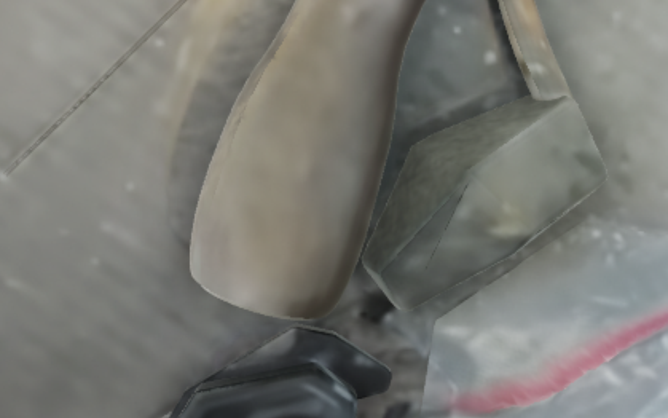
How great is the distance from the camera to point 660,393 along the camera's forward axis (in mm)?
126

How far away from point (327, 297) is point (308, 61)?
0.036m

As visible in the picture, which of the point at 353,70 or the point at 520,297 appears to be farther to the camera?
the point at 520,297

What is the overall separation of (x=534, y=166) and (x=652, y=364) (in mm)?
49

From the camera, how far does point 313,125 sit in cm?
9.1

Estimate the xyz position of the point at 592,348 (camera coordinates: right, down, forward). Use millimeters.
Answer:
(48, 26, 123)

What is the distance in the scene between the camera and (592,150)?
11.1cm

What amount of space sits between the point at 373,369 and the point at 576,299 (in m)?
0.041

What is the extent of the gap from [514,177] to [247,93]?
46 millimetres

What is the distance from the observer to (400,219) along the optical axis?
0.370 ft

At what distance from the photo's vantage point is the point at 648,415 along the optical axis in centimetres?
12.6

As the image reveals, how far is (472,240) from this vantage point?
0.107 metres

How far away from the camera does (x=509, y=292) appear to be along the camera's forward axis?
0.122 metres

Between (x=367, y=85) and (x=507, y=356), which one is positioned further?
(x=507, y=356)

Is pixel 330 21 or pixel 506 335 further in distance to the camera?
pixel 506 335

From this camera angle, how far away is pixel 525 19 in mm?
115

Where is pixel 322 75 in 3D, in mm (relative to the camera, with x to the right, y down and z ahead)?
(-2, -20, 92)

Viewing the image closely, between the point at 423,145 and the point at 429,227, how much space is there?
0.017 m

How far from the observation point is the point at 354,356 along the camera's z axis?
11.7 cm

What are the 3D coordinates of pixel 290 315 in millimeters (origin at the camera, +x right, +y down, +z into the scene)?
(-7, 16, 95)

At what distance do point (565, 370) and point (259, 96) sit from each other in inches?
3.01
